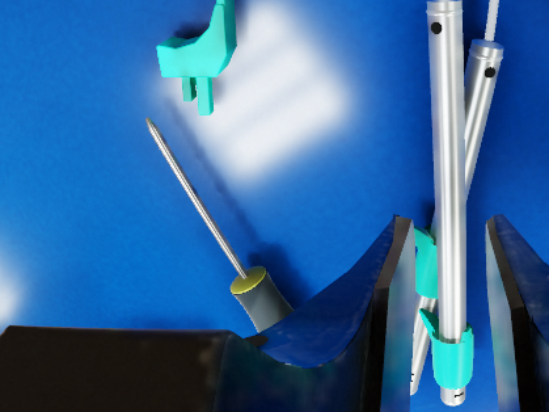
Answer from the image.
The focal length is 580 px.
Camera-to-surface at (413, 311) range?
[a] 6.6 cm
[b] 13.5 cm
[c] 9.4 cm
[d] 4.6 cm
[b]

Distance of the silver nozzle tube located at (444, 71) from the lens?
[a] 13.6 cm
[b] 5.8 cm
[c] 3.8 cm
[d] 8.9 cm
[a]

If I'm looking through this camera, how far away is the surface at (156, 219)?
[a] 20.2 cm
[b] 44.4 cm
[a]

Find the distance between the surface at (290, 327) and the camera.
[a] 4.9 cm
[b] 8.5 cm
[b]

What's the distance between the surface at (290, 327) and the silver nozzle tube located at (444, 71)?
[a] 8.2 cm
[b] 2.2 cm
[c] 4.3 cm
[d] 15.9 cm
[a]

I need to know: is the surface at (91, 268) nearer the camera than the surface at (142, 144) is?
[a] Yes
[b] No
[b]

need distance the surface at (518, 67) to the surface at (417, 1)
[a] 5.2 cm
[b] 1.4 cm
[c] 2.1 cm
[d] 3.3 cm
[d]

